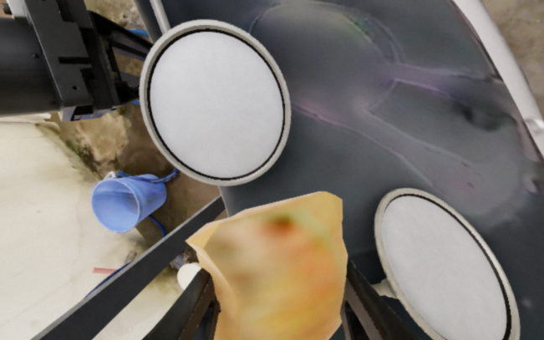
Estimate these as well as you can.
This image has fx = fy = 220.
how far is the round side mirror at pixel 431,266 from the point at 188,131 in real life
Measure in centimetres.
About 19.8 centimetres.
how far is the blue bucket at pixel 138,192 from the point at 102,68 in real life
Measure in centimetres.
About 97.3 centimetres.
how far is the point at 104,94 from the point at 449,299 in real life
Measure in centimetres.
About 27.2 centimetres.
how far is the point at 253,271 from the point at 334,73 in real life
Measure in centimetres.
About 20.6 centimetres.
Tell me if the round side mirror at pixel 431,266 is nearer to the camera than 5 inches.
No.
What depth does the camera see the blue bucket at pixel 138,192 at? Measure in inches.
About 38.3 inches.
